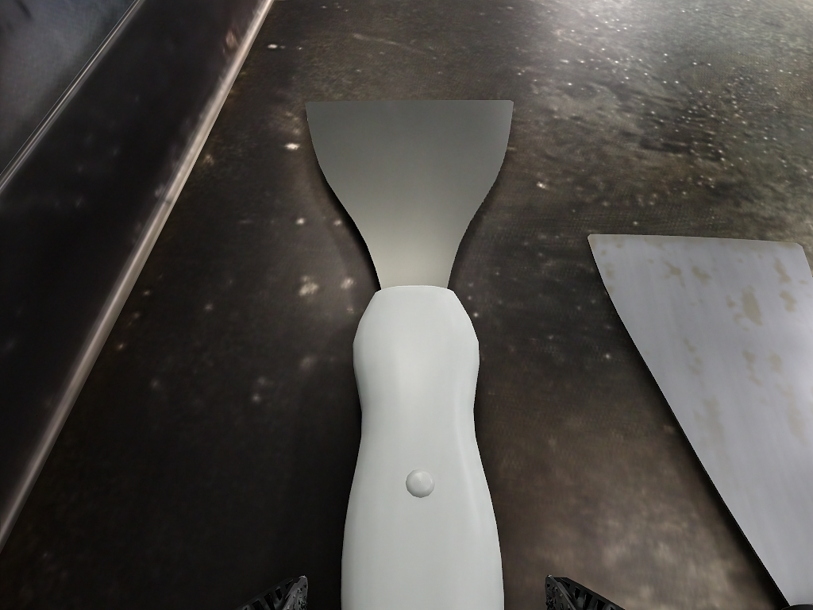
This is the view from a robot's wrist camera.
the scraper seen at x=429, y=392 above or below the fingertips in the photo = above
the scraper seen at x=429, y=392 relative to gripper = right by 2 mm, then up by 35 mm, then forward by 30 mm
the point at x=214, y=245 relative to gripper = left by 83 mm, then up by 65 mm, then forward by 105 mm
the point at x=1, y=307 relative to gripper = left by 122 mm, then up by 60 mm, then forward by 35 mm
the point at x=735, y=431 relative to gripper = right by 99 mm, then up by 19 mm, then forward by 37 mm
